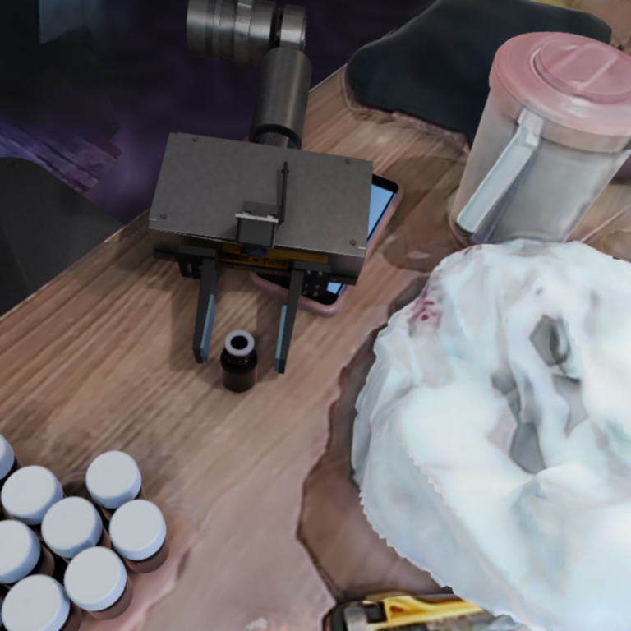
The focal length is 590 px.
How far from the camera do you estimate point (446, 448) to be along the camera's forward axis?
314 mm

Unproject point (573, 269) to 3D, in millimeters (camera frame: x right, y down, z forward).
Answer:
(189, -34, 434)

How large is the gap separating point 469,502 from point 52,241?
79.0 cm

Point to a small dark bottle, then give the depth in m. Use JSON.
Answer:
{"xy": [238, 356], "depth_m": 0.374}

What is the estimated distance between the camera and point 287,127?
44.9 centimetres

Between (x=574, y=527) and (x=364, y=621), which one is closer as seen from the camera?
(x=574, y=527)

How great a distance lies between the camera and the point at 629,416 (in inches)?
15.43

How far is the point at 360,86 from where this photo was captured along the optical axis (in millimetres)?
591

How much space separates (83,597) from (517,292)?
1.079 feet

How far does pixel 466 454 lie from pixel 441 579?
6.8 centimetres

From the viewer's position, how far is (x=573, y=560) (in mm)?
239

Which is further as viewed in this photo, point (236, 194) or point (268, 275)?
point (268, 275)

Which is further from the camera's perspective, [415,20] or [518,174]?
[415,20]

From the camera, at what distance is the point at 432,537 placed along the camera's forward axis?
0.295 metres

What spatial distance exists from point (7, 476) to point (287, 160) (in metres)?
0.274

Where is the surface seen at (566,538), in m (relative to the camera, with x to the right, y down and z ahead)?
(0.104, 0.092, 0.245)

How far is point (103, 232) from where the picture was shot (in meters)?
0.898

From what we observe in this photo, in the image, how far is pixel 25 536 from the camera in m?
0.291
